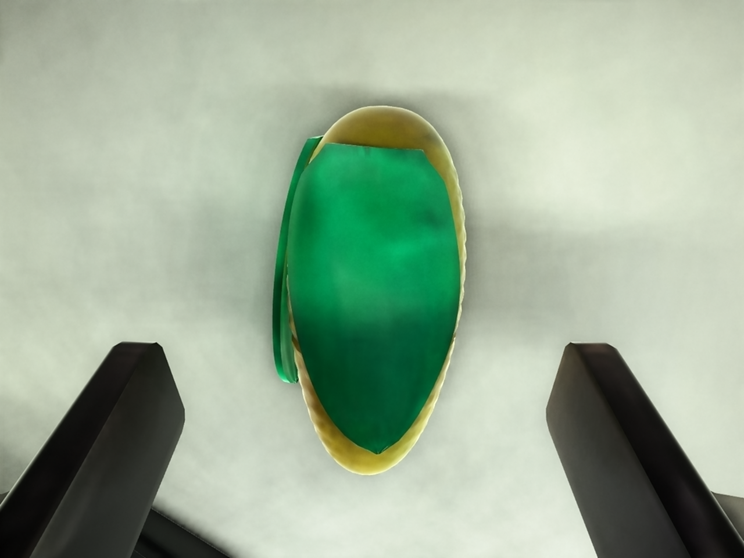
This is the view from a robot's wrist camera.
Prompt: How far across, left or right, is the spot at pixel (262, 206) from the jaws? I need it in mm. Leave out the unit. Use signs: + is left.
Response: 28

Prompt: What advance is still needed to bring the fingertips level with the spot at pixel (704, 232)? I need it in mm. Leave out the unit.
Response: 32

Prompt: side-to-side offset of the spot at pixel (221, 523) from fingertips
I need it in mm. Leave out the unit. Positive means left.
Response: 50

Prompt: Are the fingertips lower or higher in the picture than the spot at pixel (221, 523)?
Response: higher

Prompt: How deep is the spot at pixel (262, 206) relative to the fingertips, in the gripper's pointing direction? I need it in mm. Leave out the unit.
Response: 44

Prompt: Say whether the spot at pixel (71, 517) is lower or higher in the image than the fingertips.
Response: lower

